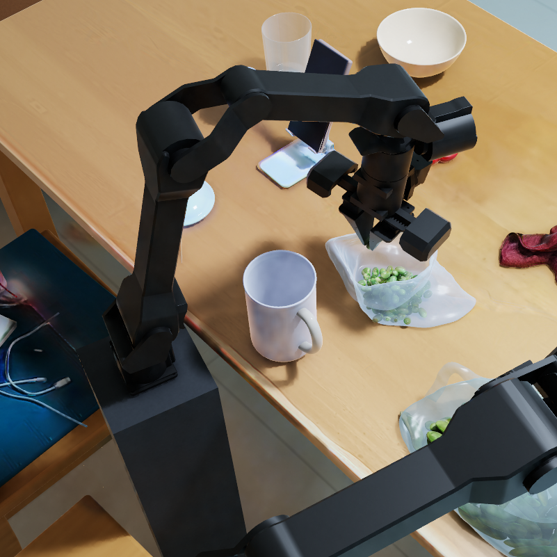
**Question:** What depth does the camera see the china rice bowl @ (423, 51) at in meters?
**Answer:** 1.5 meters

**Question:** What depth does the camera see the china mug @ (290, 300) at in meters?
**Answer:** 1.2 meters

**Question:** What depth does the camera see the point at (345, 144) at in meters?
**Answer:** 1.4 meters

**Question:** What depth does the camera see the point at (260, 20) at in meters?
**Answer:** 1.6 meters

